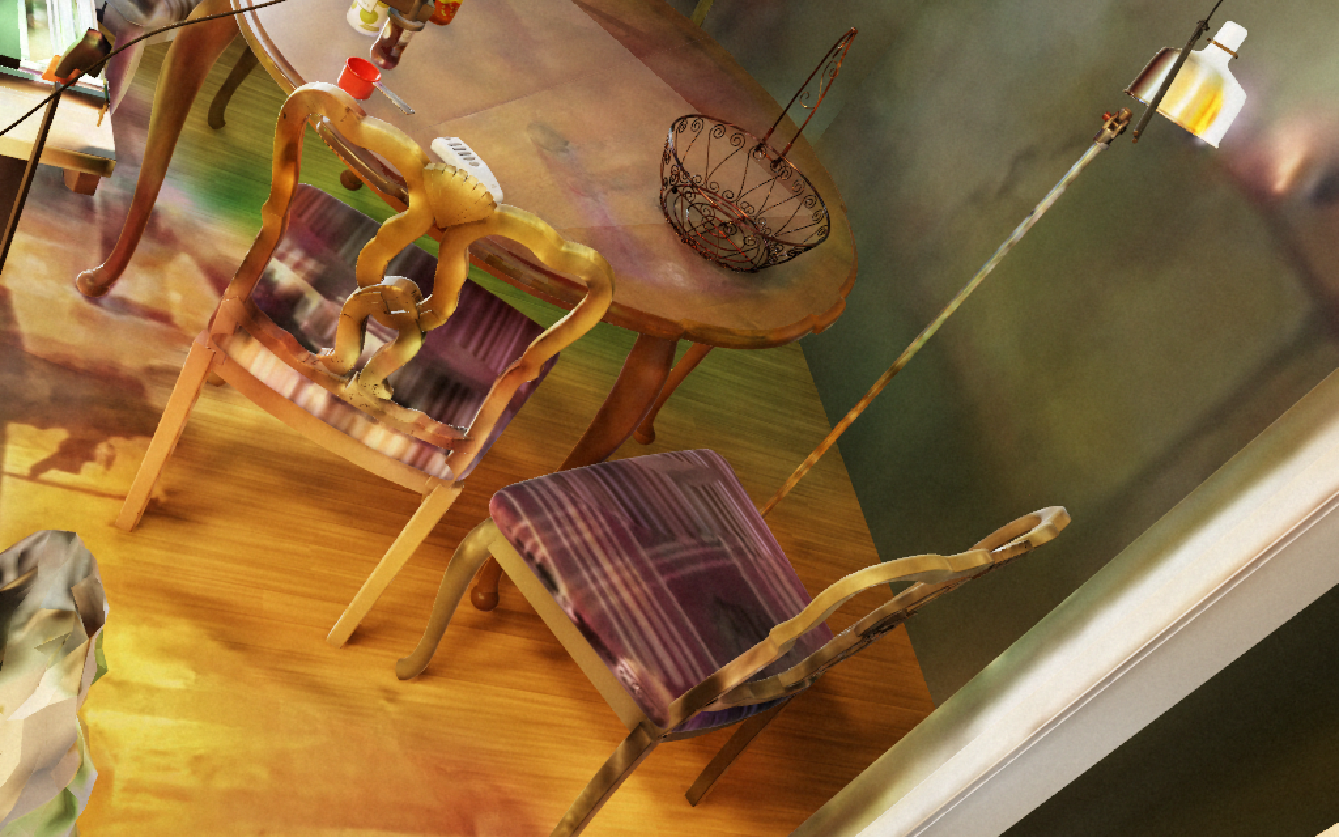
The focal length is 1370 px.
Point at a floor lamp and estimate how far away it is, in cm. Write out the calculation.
Position in the image: (1181, 73)
Endpoints: (1160, 50), (1226, 129)
Span in pixels = √((1226 - 1160)² + (129 - 50)²) = 103 px
Real span ≈ 18.9 cm
Depth = focal length · real span / span in pixels = 1370 · 18.9 / 103 = 251.4 cm
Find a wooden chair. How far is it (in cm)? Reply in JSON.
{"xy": [322, 366], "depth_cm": 188.4}
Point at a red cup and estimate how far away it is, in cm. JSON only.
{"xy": [355, 73], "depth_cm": 188.1}
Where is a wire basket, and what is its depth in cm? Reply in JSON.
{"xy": [811, 246], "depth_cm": 210.8}
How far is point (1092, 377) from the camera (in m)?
2.80
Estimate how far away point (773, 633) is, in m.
1.73
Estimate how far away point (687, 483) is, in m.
2.22
